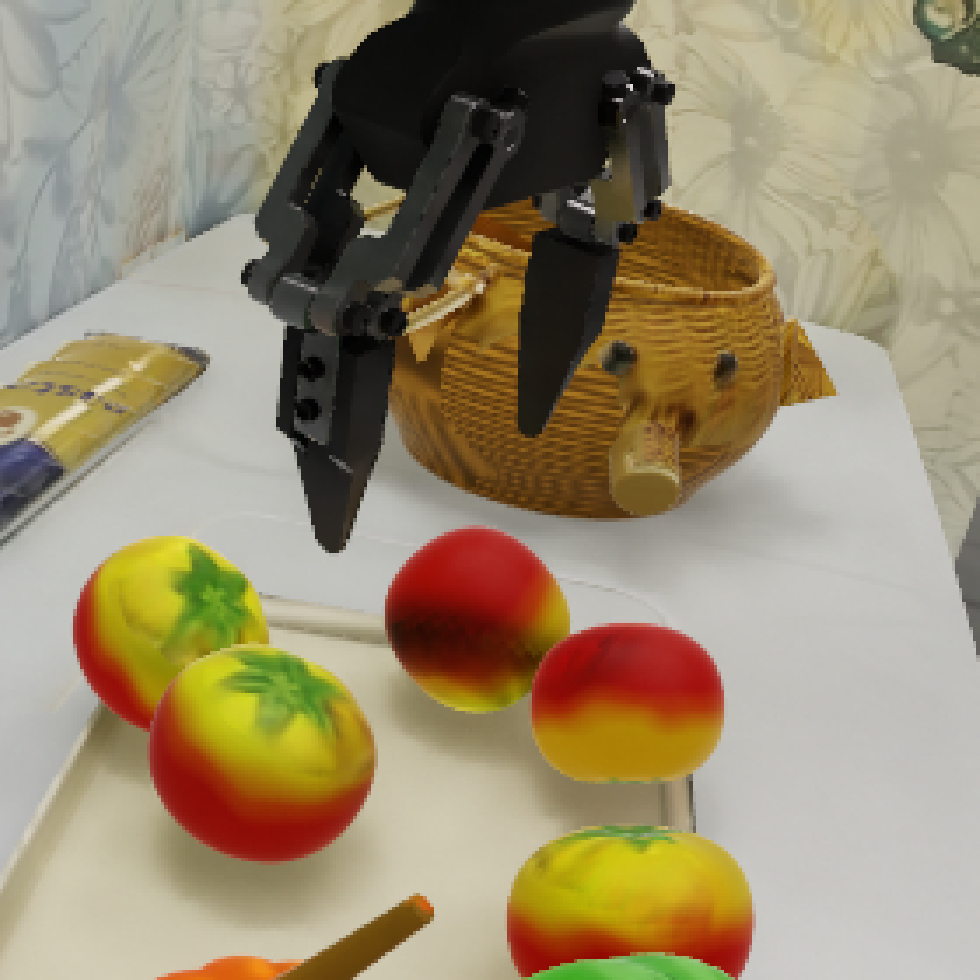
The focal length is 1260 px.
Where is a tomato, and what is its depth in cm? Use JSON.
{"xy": [656, 694], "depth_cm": 41.8}
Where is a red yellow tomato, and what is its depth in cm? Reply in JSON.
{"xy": [488, 603], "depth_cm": 45.2}
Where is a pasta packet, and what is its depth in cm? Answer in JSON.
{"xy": [33, 421], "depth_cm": 62.9}
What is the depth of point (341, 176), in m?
0.252
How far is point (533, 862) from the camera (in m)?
0.355
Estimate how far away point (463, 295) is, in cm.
58.1
